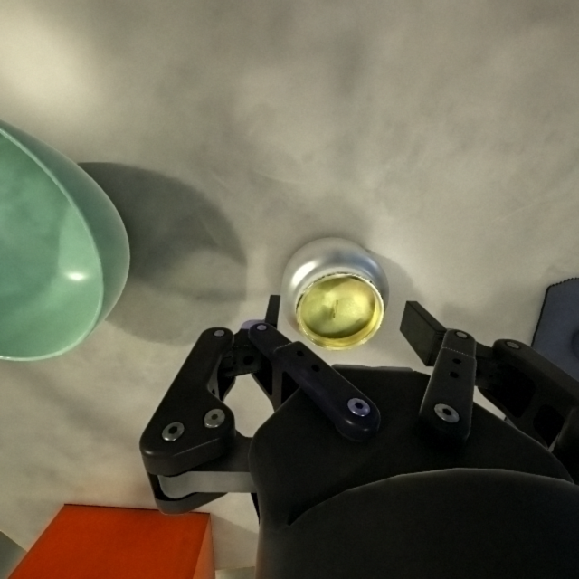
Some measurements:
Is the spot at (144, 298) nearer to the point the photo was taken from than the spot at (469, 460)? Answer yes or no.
No
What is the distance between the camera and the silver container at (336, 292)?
17.3 centimetres
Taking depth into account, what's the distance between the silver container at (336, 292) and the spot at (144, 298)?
17.8 centimetres
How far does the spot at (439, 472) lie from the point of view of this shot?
3.8 centimetres
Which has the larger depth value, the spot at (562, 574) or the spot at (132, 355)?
The spot at (132, 355)
